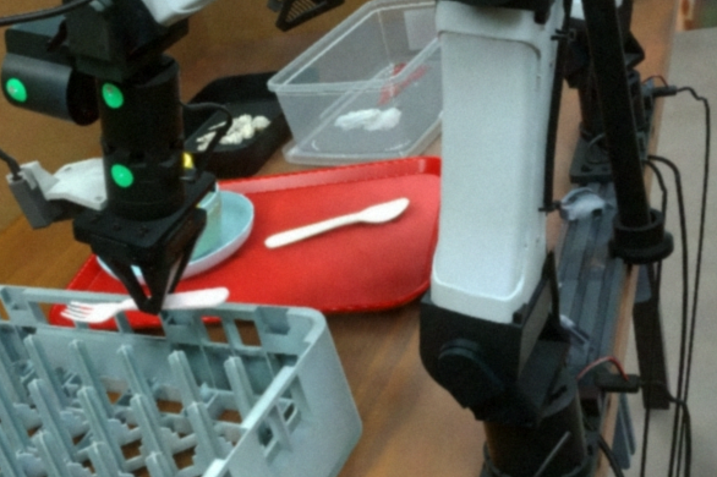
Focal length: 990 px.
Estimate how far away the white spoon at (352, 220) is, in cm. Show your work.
Real size ≈ 15.7 cm
Opposite edges: (265, 245), (407, 206)
Size in the image = √((407 − 265)² + (245 − 206)²) = 147 px
Depth = focal length × real size ÷ size in the image = 990 × 15.7 ÷ 147 = 105.7 cm
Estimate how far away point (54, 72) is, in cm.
67.0
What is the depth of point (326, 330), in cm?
73.4
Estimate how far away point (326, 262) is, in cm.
101.4
